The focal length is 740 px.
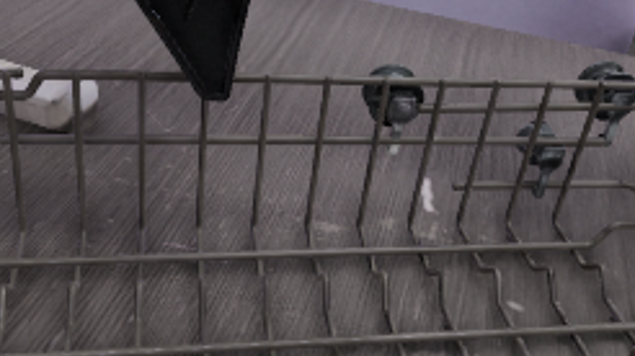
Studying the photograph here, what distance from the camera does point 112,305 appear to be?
1.147ft

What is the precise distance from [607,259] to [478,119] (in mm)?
146

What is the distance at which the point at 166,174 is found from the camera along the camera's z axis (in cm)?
43.5

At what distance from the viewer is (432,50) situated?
0.613m

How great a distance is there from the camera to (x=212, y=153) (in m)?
0.457

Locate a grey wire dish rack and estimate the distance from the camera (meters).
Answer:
(615, 86), 0.383 meters

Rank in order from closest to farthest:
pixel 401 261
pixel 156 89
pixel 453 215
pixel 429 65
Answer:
pixel 401 261 → pixel 453 215 → pixel 156 89 → pixel 429 65

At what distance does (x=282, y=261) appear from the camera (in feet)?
1.268

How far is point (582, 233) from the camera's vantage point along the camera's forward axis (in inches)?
17.12

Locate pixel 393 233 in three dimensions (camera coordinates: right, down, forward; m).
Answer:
(0.042, 0.030, 0.415)

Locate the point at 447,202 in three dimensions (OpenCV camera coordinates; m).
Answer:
(0.077, 0.014, 0.444)

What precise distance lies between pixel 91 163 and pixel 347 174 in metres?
0.153

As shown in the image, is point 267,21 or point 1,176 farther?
point 267,21

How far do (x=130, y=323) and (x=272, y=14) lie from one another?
0.365 meters

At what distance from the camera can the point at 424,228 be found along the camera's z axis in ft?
1.384

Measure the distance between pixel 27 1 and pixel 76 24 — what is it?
0.061 meters

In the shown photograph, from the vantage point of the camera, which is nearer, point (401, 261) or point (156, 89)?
point (401, 261)

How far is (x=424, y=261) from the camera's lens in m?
0.391
